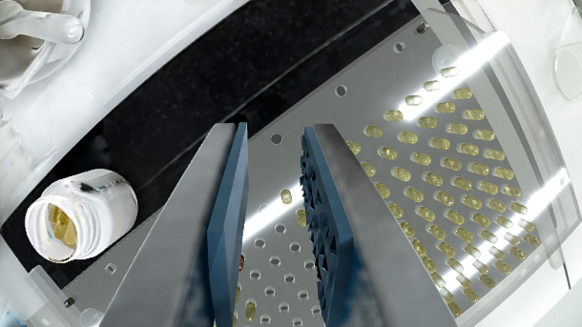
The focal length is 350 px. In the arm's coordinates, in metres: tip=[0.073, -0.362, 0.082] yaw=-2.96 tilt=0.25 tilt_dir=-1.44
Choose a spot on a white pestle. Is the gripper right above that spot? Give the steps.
White pestle: at (12, 17)
Where the gripper would land: (269, 135)
Gap right in the picture: about -0.176 m
Gap up in the picture: about 0.087 m
Picture right, in the arm's axes = (cos(yaw), sin(yaw)) = (cos(-2.96), sin(-2.96)) = (-0.984, -0.181)
Picture up, in the arm's axes = (-sin(yaw), cos(yaw)) = (0.181, -0.984)
Move = gap right * picture right + gap up * picture up = -0.176 * (-0.984, -0.181) + 0.087 * (0.181, -0.984) = (0.189, -0.054) m
Goal = tip + move = (0.073, -0.362) + (0.189, -0.054) = (0.262, -0.416) m
Length of the move = sqrt(0.189^2 + (-0.054)^2) = 0.197 m
Lined up (within 0.02 m)? 0.197 >= 0.02, so no
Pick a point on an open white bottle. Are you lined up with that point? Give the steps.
Open white bottle: at (96, 194)
Where the gripper would land: (269, 135)
Gap right in the picture: about -0.100 m
Gap up in the picture: about -0.031 m
Picture right, in the arm's axes = (cos(yaw), sin(yaw)) = (cos(-2.96), sin(-2.96)) = (-0.984, -0.181)
Picture up, in the arm's axes = (-sin(yaw), cos(yaw)) = (0.181, -0.984)
Move = gap right * picture right + gap up * picture up = -0.100 * (-0.984, -0.181) + (-0.031) * (0.181, -0.984) = (0.093, 0.049) m
Goal = tip + move = (0.073, -0.362) + (0.093, 0.049) = (0.166, -0.313) m
Length of the move = sqrt(0.093^2 + 0.049^2) = 0.105 m
Lined up (within 0.02 m)? 0.105 >= 0.02, so no
